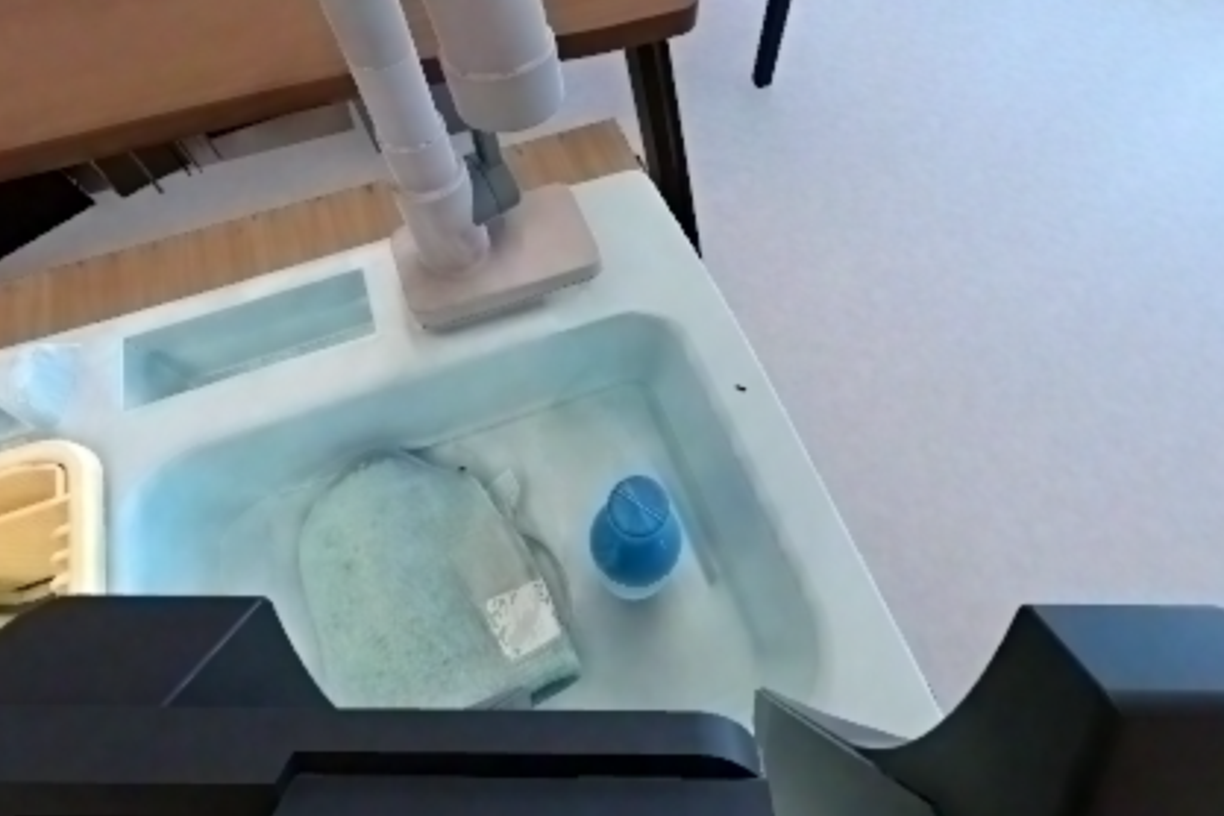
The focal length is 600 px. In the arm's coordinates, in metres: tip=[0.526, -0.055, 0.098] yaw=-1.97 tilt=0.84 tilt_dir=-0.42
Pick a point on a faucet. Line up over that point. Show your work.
Faucet: pixel (532, 248)
Spot straight below the gripper: (637, 692)
Error right in the picture: about -0.046 m
Error up in the picture: about 0.164 m
Picture right, in the arm's axes = (cos(yaw), sin(yaw)) = (cos(-1.97), sin(-1.97)) = (-0.389, -0.921)
Picture up, in the arm's axes = (-sin(yaw), cos(yaw)) = (0.921, -0.389)
Move = error right * picture right + error up * picture up = -0.046 * (-0.389, -0.921) + 0.164 * (0.921, -0.389) = (0.169, -0.021) m
Target = tip + move = (0.526, -0.055) + (0.169, -0.021) = (0.695, -0.076) m
Distance to move = sqrt(0.169^2 + (-0.021)^2) = 0.170 m
Lined up to begin with (within 0.02 m)? 0.170 >= 0.02, so no
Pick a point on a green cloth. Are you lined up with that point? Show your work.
Green cloth: pixel (380, 529)
Spot straight below the gripper: (637, 692)
Error right in the picture: about -0.106 m
Error up in the picture: about 0.057 m
Picture right, in the arm's axes = (cos(yaw), sin(yaw)) = (cos(-1.97), sin(-1.97)) = (-0.389, -0.921)
Picture up, in the arm's axes = (-sin(yaw), cos(yaw)) = (0.921, -0.389)
Move = error right * picture right + error up * picture up = -0.106 * (-0.389, -0.921) + 0.057 * (0.921, -0.389) = (0.094, 0.075) m
Target = tip + move = (0.526, -0.055) + (0.094, 0.075) = (0.620, 0.020) m
Distance to move = sqrt(0.094^2 + 0.075^2) = 0.120 m
Lined up (within 0.02 m)? 0.120 >= 0.02, so no
